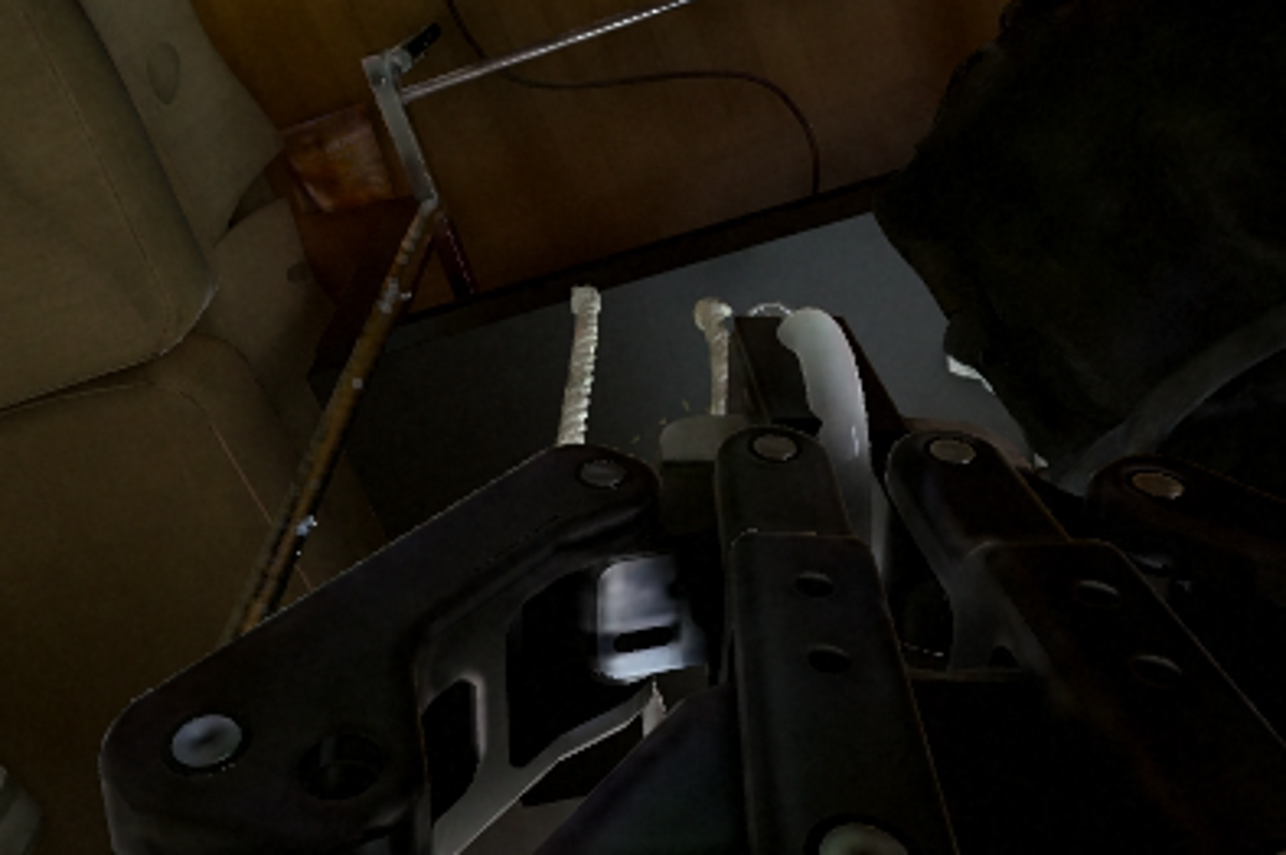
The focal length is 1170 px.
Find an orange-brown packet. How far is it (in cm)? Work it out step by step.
Position in the image: (341, 171)
Edge pixels: (319, 117), (349, 208)
Size in the image = sqrt((349 - 319)**2 + (208 - 117)**2) = 96 px
Actual size ~ 11.8 cm
Distance = focal length * actual size / size in the image = 1170 * 11.8 / 96 = 143.8 cm
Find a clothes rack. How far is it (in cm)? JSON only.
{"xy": [376, 331], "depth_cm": 103.5}
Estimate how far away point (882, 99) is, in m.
1.37
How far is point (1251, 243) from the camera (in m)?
0.52
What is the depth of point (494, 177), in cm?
145.0
